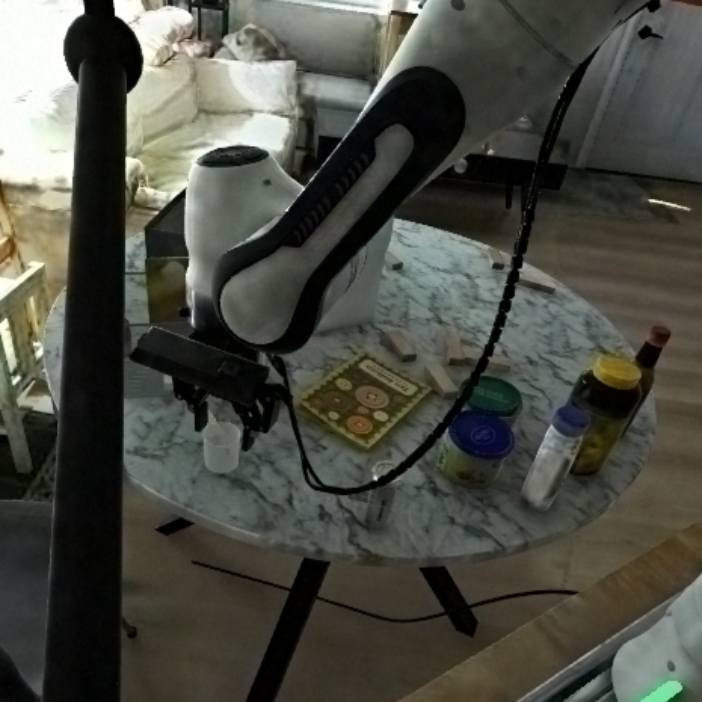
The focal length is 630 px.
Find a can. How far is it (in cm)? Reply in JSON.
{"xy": [461, 473], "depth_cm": 82.7}
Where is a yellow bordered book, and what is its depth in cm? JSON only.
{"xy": [367, 390], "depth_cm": 96.1}
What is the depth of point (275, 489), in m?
0.80
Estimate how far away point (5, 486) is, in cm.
172.2
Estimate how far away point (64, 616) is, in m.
0.18
